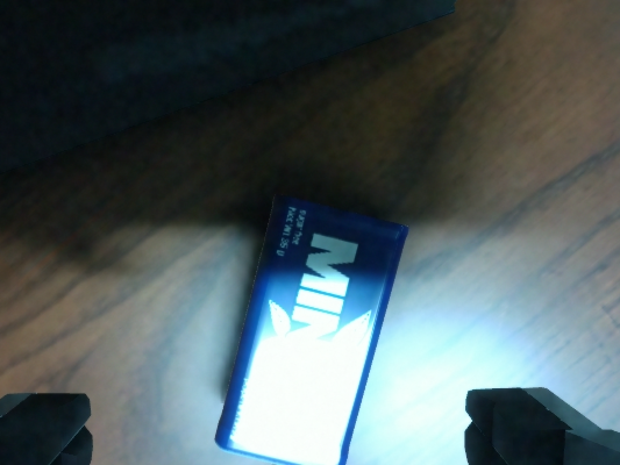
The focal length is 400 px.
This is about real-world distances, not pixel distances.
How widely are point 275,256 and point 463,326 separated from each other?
0.073 m

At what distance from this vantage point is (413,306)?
0.455 feet

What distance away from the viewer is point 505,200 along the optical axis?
0.451 ft

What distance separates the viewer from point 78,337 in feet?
0.440

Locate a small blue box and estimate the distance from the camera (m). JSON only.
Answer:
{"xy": [346, 283], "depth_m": 0.114}

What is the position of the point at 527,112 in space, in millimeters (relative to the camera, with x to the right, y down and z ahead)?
(71, -40, 135)

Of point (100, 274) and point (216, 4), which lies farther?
point (100, 274)

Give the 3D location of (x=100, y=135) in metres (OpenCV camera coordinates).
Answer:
(-0.066, -0.031, 0.124)

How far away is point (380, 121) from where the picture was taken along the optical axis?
5.24 inches

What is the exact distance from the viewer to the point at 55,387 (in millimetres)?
135

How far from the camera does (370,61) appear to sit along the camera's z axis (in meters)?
0.131

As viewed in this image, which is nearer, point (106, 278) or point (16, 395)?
point (16, 395)

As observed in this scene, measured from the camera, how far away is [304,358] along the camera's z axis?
0.378ft

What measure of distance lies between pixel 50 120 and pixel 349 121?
86 millimetres

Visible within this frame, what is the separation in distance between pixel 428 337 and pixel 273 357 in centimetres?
5.7

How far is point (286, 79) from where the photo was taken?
0.131 m

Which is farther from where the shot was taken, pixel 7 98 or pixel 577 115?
pixel 577 115
